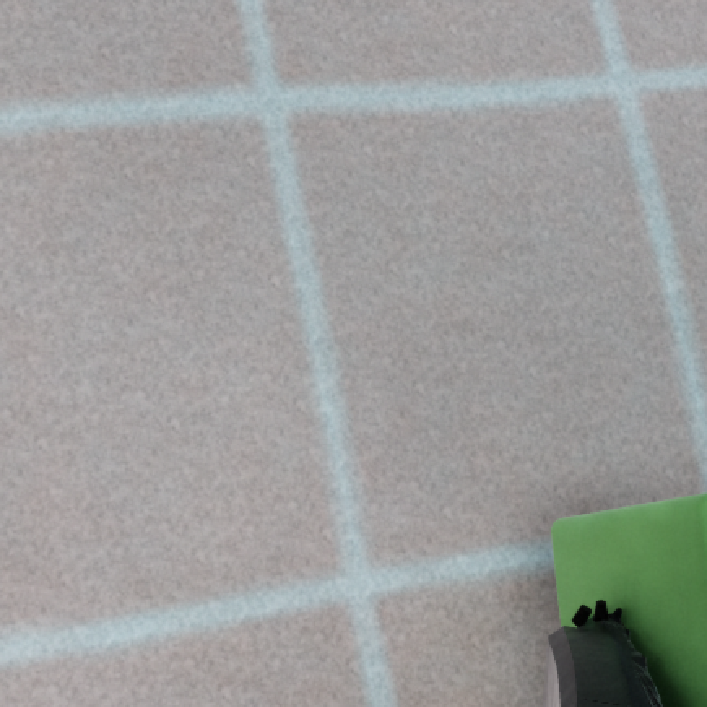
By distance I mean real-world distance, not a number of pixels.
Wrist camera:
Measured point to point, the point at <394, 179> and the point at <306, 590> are 4.2 cm apart.
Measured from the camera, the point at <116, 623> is 13.1 cm away.
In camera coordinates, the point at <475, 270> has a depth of 15.2 cm.
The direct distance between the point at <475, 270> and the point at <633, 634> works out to 5.0 cm.
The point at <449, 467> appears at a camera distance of 14.5 cm.
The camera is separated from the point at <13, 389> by 13.3 cm.
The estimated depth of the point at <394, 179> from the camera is 15.1 cm.
